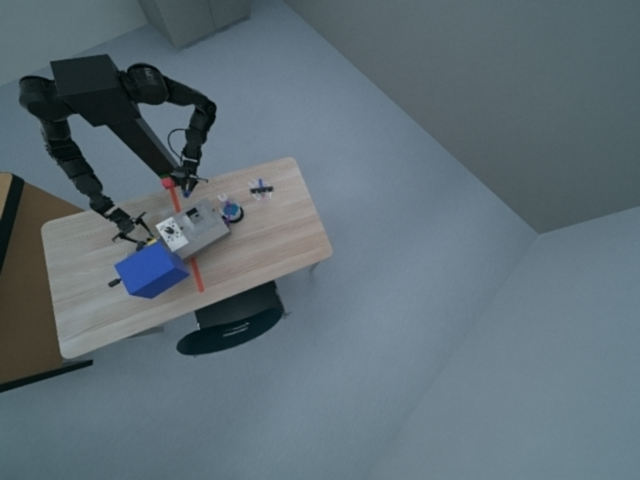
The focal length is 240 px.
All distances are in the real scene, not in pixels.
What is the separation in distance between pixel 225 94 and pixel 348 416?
2.884m

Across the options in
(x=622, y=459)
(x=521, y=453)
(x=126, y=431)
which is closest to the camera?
(x=622, y=459)

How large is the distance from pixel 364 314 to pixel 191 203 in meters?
1.428

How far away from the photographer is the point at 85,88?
684mm

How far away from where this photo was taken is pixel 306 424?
162.2 cm

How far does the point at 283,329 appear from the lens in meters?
1.763

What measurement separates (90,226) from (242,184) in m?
0.698

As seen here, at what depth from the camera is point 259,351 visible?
170.2 cm

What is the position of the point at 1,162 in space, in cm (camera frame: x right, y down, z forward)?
(-241.8, -58.8, 180.9)

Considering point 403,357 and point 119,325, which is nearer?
point 119,325

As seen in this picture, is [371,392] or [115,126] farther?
[371,392]

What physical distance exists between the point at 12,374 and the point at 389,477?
207.0cm

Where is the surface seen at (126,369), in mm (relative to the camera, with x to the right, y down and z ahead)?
(-1273, 852, 1567)

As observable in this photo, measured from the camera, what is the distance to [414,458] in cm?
143.1

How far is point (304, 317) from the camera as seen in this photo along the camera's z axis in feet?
5.924

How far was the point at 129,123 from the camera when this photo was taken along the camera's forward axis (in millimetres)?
848

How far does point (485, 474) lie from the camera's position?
1095 millimetres
